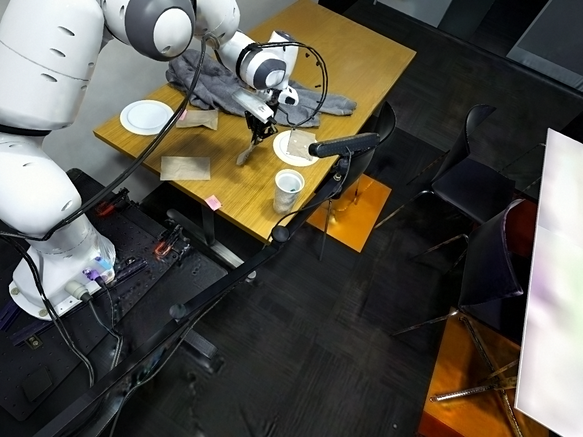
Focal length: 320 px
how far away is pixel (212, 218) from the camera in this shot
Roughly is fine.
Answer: 1.5 metres
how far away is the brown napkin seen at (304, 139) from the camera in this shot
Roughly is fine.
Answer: 1.3 metres
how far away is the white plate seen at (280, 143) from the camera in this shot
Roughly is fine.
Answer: 1.2 metres
